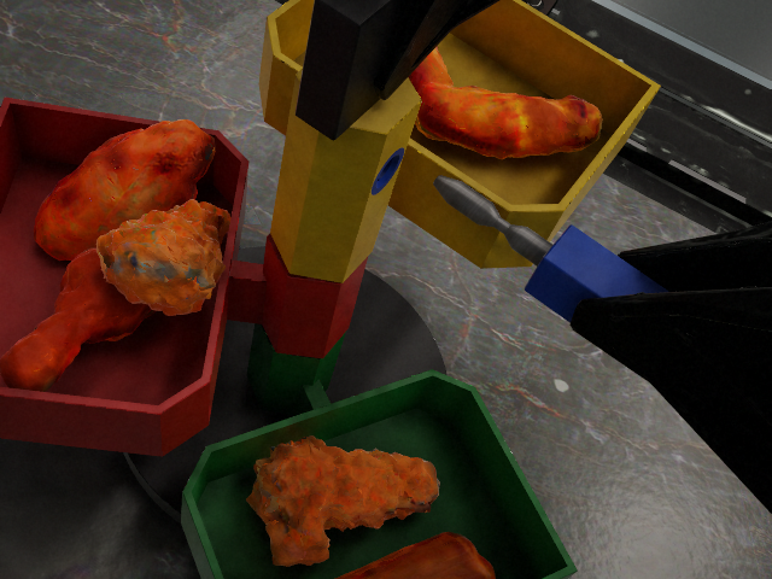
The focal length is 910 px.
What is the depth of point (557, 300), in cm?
26.7
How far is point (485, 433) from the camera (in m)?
0.38
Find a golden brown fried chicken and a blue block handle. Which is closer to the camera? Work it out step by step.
Golden brown fried chicken: at (164, 253), depth ≈ 29.9 cm
Blue block handle: at (600, 272), depth ≈ 26.0 cm
Compare the depths: 26.0 < 29.9
Closer to the camera: blue block handle
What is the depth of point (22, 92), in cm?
48.3
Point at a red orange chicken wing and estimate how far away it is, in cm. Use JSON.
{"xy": [440, 110], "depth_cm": 33.8}
